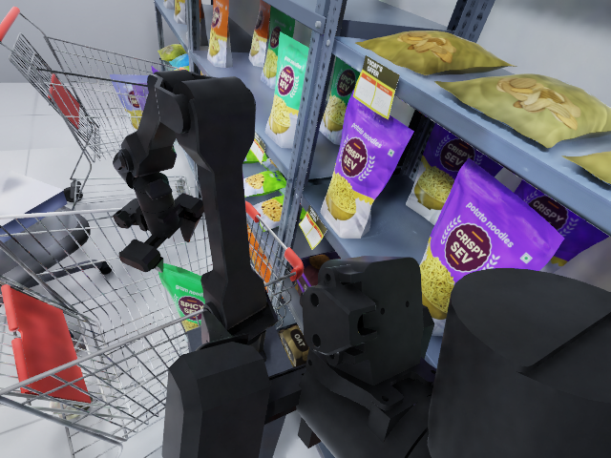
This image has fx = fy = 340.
In this picture, how far from the camera is point column 189, row 120?
Approx. 32.1cm

Estimate the distance between the camera and the purple snack bag at column 349, row 209.
Approx. 76.0cm

Less than 20cm between the lens and point column 544, row 286?
Yes

